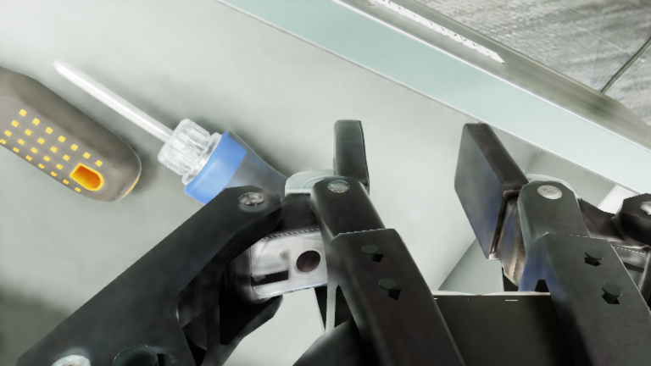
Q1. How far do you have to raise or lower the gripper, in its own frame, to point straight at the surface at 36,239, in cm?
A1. 10 cm down

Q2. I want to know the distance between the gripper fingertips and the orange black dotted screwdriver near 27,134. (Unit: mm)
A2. 176 mm

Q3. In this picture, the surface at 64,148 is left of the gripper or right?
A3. left

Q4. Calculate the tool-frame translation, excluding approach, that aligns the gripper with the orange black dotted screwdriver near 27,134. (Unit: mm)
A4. 154 mm to the left, 28 mm down

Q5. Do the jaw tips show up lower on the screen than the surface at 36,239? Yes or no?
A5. no

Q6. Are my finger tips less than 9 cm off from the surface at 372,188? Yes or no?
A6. no

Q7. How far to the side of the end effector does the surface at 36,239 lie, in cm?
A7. 18 cm to the left

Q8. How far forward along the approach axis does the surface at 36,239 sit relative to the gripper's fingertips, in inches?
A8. 4 in

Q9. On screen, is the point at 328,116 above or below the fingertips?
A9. above

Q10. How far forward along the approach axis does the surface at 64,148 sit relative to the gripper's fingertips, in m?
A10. 0.08 m

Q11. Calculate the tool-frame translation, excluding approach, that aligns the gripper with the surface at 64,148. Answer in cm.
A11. 14 cm to the left, 4 cm down

